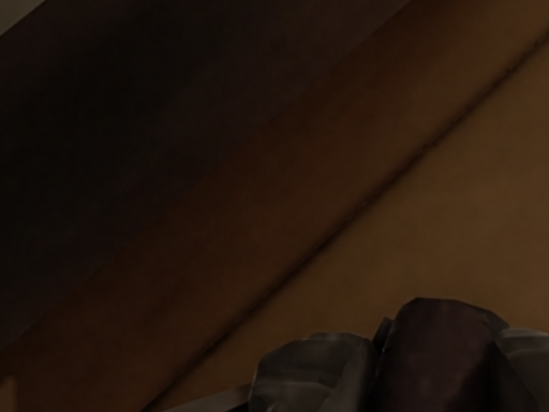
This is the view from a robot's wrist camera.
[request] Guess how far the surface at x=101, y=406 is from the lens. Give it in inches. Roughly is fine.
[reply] 7 inches.
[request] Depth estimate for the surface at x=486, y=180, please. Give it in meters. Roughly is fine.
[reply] 0.18 meters.
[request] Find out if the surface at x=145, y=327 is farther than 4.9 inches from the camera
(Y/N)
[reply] Y.
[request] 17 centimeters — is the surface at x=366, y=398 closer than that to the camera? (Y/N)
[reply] Y.
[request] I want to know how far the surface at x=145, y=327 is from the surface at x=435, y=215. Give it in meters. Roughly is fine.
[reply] 0.04 meters.
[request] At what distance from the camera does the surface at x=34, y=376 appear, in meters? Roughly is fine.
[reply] 0.15 meters.
